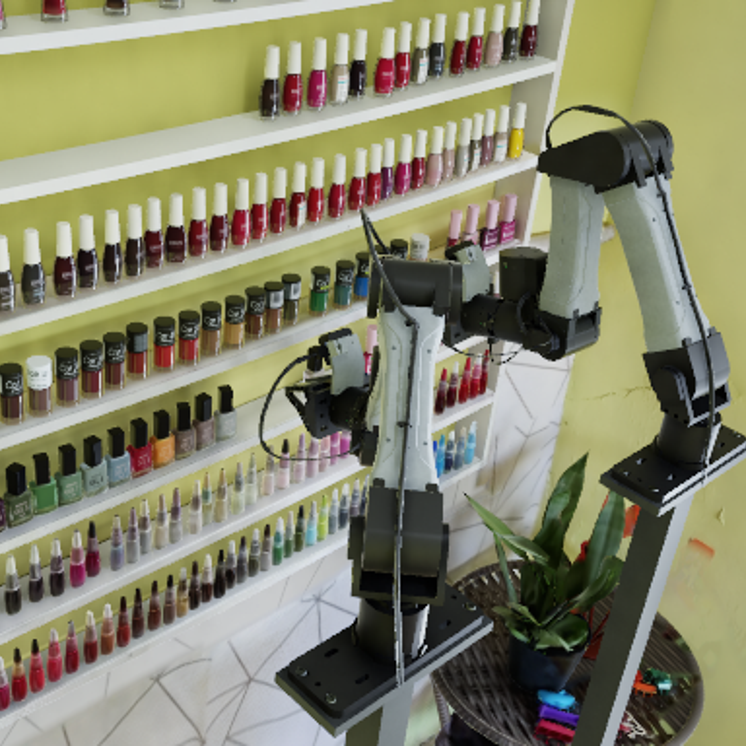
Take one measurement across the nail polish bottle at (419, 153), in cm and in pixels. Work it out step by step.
Real size ≈ 8.5 cm
Endpoints: (417, 192), (421, 130)
Apparent size = √((421 - 417)² + (192 - 130)²) = 62 px
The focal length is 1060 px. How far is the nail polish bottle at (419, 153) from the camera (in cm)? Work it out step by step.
Depth = focal length × real size / apparent size = 1060 × 8.5 / 62 = 145.3 cm
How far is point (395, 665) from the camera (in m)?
0.95
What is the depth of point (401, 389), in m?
0.99
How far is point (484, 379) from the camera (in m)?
1.82
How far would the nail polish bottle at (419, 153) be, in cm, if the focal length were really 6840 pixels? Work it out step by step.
Depth = focal length × real size / apparent size = 6840 × 8.5 / 62 = 937.7 cm
